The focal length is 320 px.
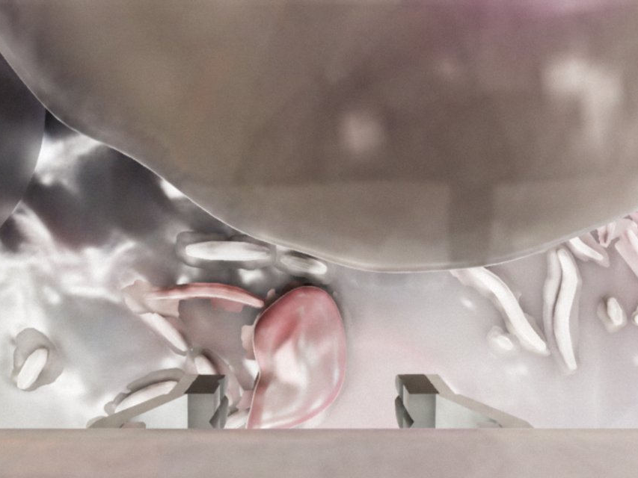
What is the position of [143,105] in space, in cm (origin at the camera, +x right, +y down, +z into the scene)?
(-5.7, -4.3, 10.3)

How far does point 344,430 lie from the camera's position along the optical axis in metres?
0.068

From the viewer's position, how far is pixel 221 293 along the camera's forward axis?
0.161 metres

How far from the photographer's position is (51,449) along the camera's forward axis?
0.194 feet

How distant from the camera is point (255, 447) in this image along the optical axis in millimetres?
61

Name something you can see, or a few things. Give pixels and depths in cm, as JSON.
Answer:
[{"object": "red curved organ", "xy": [315, 337], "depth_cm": 15.3}]

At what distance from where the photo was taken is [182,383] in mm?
106

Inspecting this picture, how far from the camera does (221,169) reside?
104mm

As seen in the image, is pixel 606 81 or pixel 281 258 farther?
pixel 281 258

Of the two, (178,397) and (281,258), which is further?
(281,258)

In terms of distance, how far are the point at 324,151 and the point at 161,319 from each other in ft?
0.396

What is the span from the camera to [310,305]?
0.506 ft

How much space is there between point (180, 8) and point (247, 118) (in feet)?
0.134

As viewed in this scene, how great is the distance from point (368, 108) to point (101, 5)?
9.2cm

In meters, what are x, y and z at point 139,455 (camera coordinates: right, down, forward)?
(-0.033, 0.040, 0.058)

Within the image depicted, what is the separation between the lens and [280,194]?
10.4cm

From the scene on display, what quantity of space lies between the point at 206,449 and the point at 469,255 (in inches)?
3.58
